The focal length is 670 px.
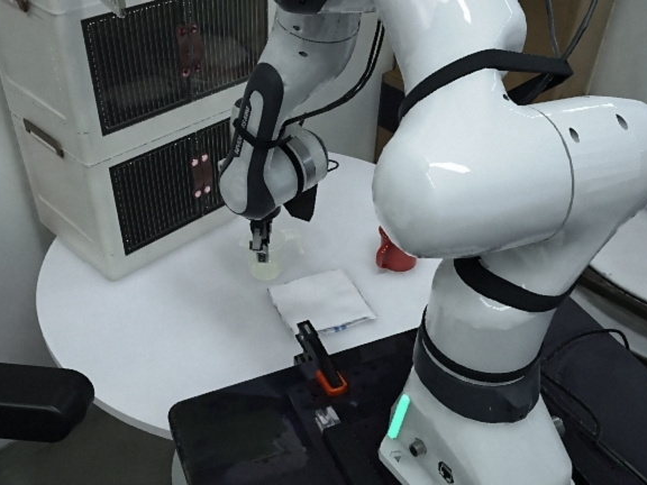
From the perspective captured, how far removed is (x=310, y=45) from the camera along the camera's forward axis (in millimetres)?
827

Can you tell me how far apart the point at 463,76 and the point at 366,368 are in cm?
45.6

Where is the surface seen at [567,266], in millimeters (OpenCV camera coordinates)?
(200, 20, 555)

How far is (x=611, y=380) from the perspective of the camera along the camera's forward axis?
34.41 inches

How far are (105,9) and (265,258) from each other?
513mm

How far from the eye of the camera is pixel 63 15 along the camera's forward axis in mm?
990

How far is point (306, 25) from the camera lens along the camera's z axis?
80.7cm

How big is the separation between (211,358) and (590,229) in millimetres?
783

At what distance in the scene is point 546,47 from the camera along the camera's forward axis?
68.68 inches

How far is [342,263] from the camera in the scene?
1.386 meters

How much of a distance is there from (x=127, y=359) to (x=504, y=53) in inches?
34.33

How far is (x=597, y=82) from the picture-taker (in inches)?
80.54

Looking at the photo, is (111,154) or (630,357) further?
(111,154)

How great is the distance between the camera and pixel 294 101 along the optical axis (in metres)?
0.877

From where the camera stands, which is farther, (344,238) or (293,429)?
(344,238)

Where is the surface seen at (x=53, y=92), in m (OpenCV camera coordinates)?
(-0.456, -0.253, 1.115)
